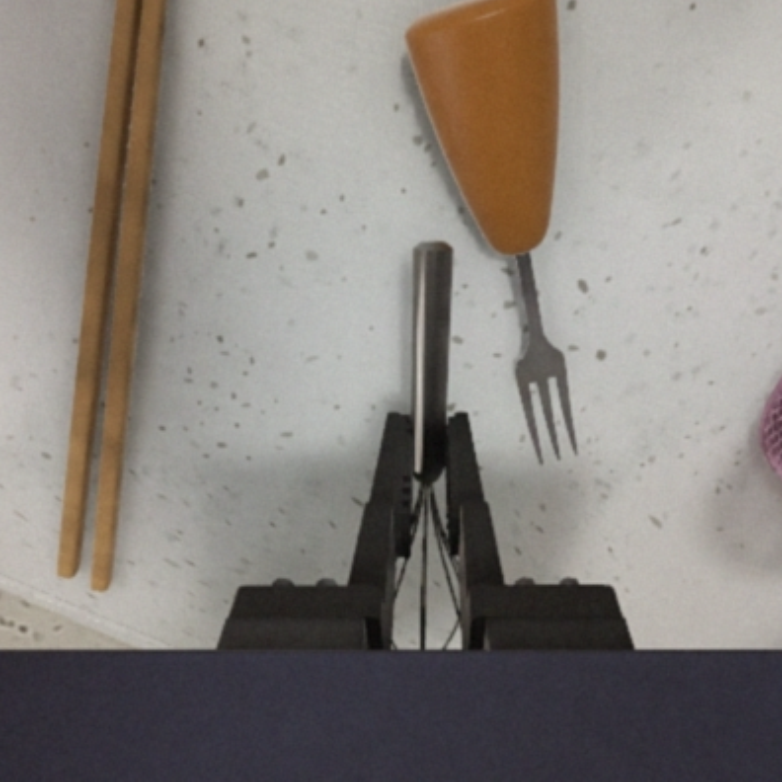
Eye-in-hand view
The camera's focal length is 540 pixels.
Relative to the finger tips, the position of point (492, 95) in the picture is higher.
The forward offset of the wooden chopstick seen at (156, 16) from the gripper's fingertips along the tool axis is 3.7 centimetres.
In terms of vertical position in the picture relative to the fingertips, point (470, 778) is further down.
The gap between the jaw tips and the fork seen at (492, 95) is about 8.8 centimetres.
